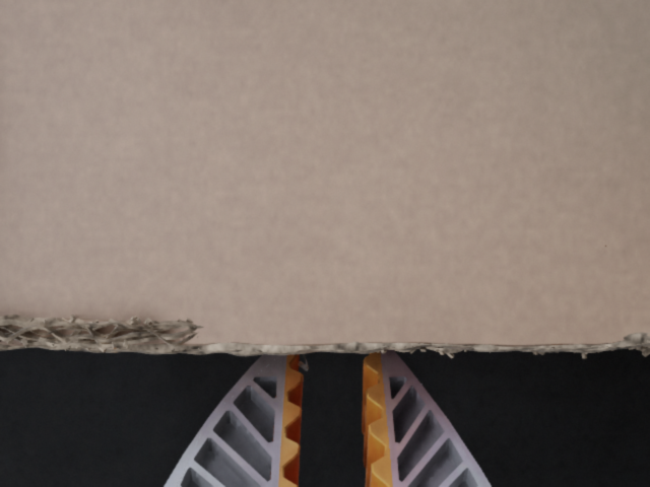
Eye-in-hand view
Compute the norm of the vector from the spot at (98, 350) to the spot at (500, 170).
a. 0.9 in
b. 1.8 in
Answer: b
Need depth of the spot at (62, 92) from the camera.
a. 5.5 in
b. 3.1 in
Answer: b
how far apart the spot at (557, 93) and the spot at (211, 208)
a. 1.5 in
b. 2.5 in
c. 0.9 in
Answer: a
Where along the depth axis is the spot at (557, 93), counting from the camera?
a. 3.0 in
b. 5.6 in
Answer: a
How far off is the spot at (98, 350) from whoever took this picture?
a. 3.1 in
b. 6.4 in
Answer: a
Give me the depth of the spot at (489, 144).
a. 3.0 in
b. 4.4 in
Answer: a
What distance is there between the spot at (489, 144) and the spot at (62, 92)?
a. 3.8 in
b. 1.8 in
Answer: b
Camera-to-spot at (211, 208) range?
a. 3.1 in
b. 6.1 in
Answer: a
